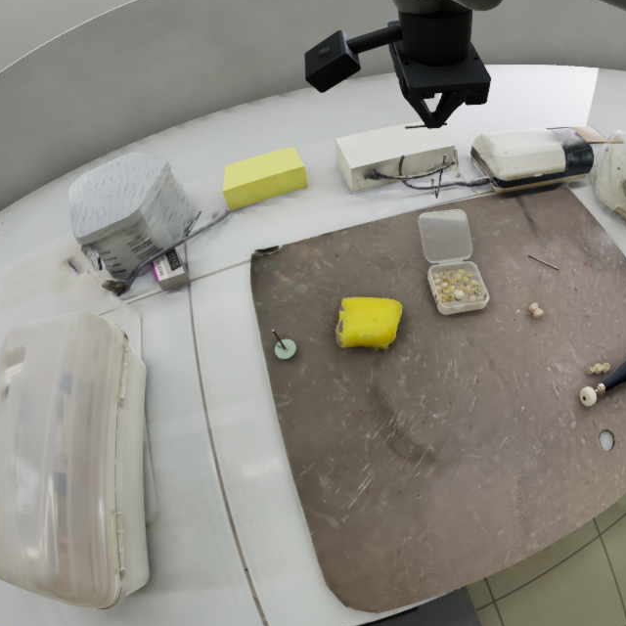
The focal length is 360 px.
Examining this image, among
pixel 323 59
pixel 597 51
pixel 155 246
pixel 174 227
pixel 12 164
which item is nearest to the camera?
pixel 323 59

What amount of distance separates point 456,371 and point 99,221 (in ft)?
1.479

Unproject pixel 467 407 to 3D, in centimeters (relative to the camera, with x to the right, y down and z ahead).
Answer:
(14.9, 9.4, 32.4)

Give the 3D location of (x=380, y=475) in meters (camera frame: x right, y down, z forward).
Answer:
(0.060, 0.149, 0.305)

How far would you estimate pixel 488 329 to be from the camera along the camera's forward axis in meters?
0.362

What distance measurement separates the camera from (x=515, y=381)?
328mm

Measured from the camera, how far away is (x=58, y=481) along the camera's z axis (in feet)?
0.708

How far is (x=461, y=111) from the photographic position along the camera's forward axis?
23.38 inches

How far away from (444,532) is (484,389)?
0.146 meters

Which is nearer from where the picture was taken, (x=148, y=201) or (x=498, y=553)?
(x=498, y=553)

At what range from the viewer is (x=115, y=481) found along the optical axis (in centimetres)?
26.2

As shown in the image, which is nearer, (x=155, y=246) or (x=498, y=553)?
(x=498, y=553)

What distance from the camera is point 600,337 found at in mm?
332

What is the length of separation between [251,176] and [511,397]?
1.410 feet

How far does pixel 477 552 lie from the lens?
0.253m

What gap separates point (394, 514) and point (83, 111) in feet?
2.832

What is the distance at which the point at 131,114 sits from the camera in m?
0.623
